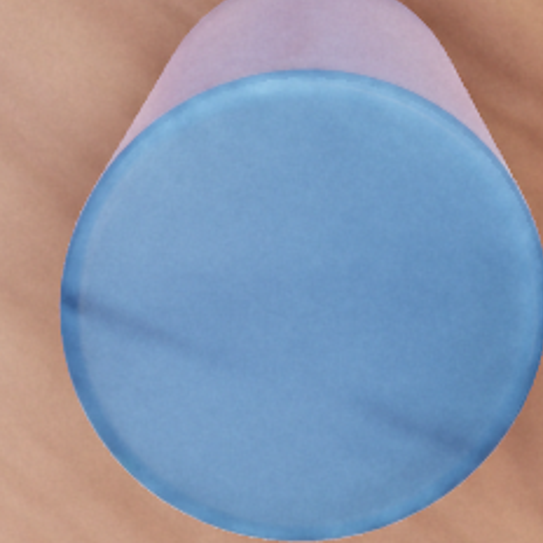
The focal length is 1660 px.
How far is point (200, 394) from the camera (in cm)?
10.1
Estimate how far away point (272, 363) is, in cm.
10.0
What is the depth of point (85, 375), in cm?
10.0
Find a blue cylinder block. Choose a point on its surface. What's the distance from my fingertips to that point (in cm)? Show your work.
Where the fingertips would meet: at (222, 296), depth ≈ 12.2 cm
Blue cylinder block: at (345, 340), depth ≈ 10.0 cm
Forward = object depth - fingertip depth = 10.0 - 12.2 = -2.2 cm
Right of the fingertips ≈ 0.9 cm
Down from the fingertips ≈ 0.1 cm
Total distance = √(forward² + right² + down²) = √((-2.2)² + 0.9² + 0.1²) = 2.4 cm
